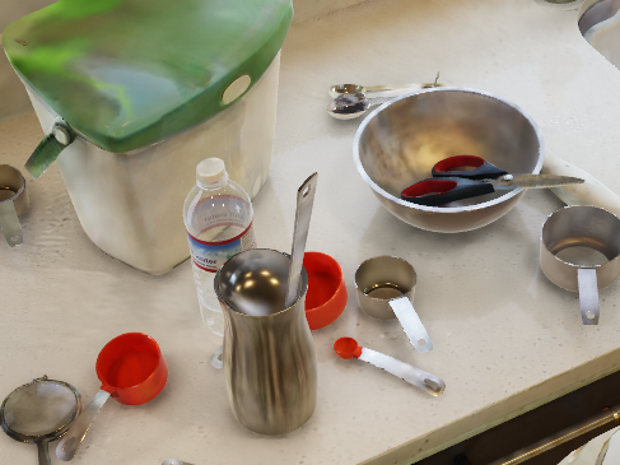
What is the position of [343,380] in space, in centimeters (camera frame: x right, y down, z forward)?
(3.1, 13.8, 138.2)

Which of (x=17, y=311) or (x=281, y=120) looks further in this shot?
(x=281, y=120)

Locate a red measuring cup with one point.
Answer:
(138, 382)

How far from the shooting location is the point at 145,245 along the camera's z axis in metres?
1.453

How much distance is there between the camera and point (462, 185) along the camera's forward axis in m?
1.490

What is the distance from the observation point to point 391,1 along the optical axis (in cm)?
182.9

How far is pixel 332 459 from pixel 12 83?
62.0 centimetres

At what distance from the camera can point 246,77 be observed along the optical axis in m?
1.399

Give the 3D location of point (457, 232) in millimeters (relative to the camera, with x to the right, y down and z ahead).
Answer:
(152, 0, 1520)

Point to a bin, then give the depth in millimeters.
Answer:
(127, 32), 1396 millimeters

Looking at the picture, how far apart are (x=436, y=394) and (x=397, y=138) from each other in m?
0.331

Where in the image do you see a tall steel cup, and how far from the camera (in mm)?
[289,385], 1289 mm

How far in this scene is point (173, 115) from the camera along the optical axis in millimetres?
1343

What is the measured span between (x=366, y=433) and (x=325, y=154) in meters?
0.392

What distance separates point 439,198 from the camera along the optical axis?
1496 millimetres

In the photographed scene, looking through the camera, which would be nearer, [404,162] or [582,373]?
[582,373]

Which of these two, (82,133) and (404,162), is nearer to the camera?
(82,133)

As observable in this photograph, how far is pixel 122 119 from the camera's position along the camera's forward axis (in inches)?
52.04

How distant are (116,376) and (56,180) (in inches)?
12.09

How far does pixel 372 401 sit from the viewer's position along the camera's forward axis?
1.361m
